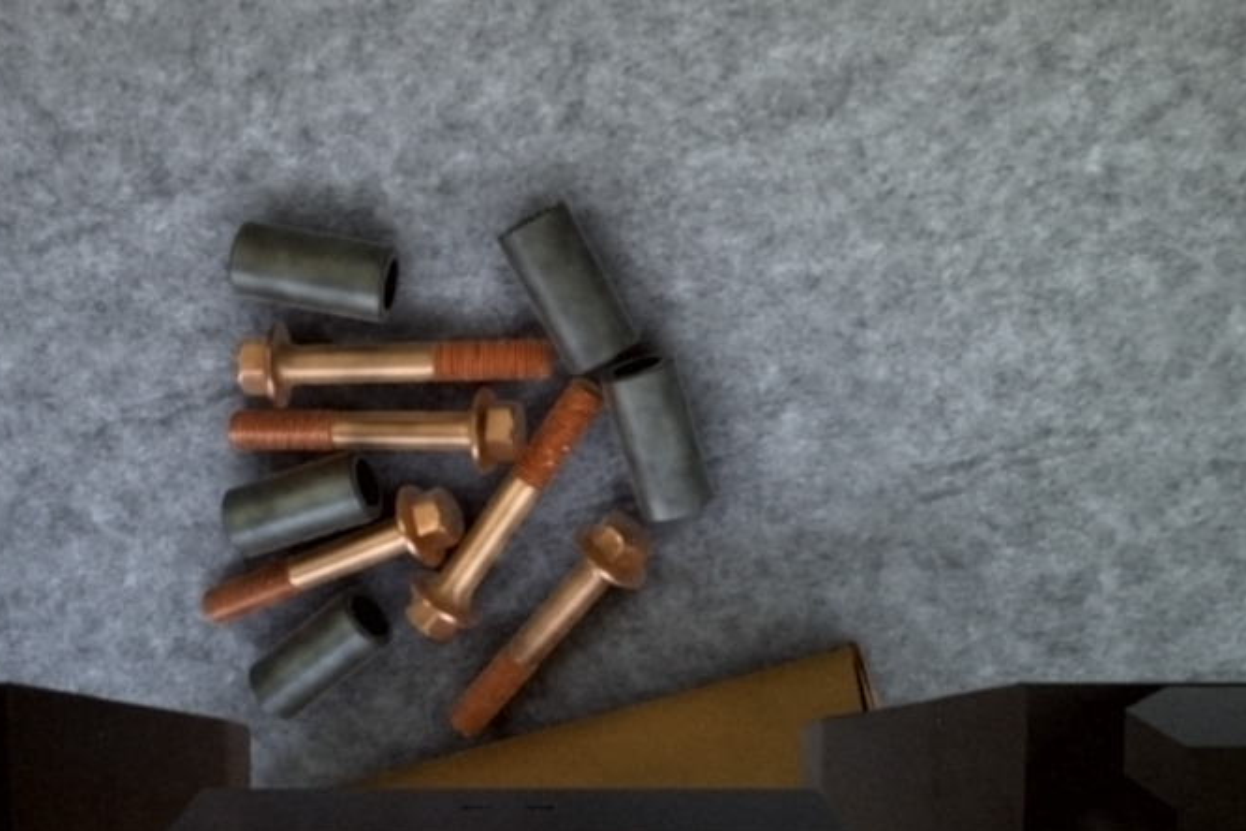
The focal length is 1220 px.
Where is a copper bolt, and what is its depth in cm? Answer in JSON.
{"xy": [436, 510], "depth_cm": 29.3}
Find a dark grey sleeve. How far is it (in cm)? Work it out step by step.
Pixel: (651, 437)
Endpoints: (634, 359), (682, 518)
Apparent span = sqrt((682 - 634)^2 + (518 - 359)^2) = 166 px
Physical span: about 3.9 cm
Distance = focal length * physical span / apparent span = 1220 * 3.9 / 166 = 28.7 cm
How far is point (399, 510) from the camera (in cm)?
29.3
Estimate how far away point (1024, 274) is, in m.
0.28
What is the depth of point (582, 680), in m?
0.32
